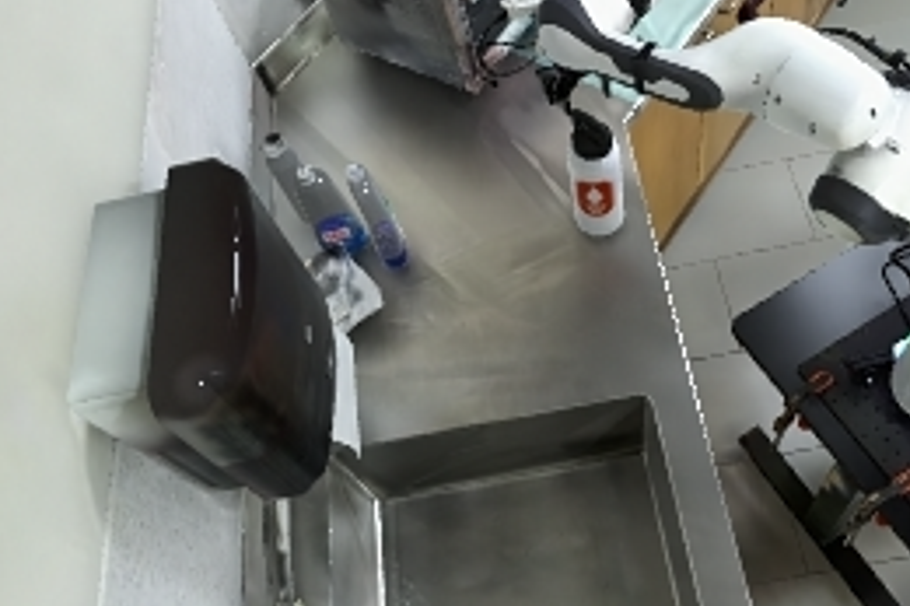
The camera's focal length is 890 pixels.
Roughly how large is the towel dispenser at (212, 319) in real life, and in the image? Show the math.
Actual size: about 43.3 cm
Edges: (190, 483), (233, 168)
Size in pixels = sqrt((233 - 190)^2 + (483 - 168)^2) = 318 px
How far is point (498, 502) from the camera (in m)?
1.692
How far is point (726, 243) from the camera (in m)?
2.613
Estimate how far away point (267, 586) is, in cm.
141.6
